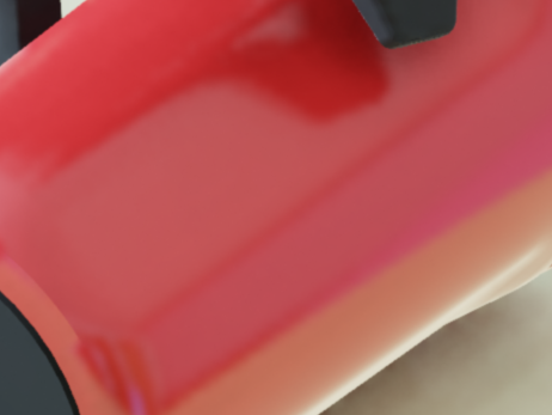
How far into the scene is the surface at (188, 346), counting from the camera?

37.6 cm

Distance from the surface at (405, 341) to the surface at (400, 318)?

0.9 cm

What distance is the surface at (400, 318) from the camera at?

41.5 cm

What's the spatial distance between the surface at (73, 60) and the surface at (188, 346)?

4.9 cm

